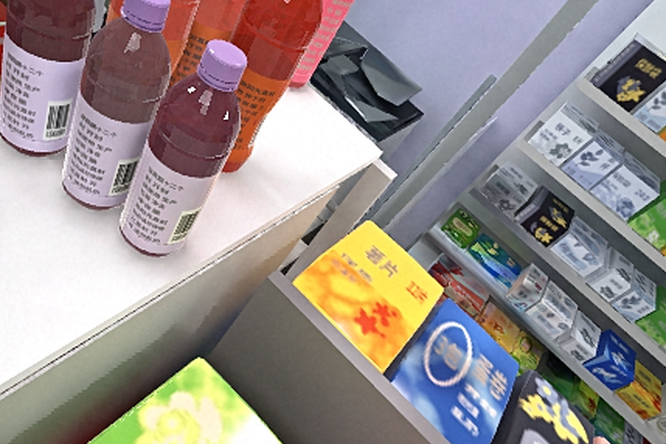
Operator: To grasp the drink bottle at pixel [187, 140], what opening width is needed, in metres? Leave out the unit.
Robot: 0.063
